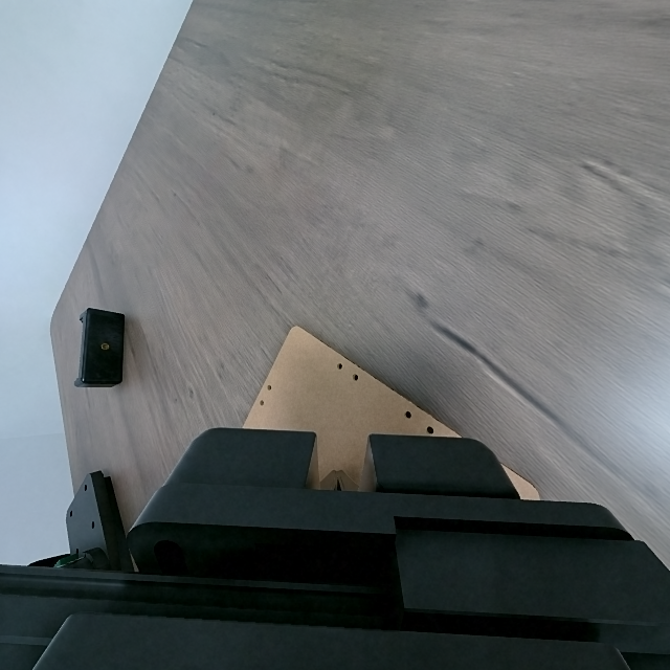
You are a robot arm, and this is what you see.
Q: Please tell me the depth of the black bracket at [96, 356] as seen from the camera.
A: 30.1 centimeters from the camera.
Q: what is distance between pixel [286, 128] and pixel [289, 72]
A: I get 5.3 centimeters.
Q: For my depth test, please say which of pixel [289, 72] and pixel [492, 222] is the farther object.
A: Pixel [289, 72] is farther.
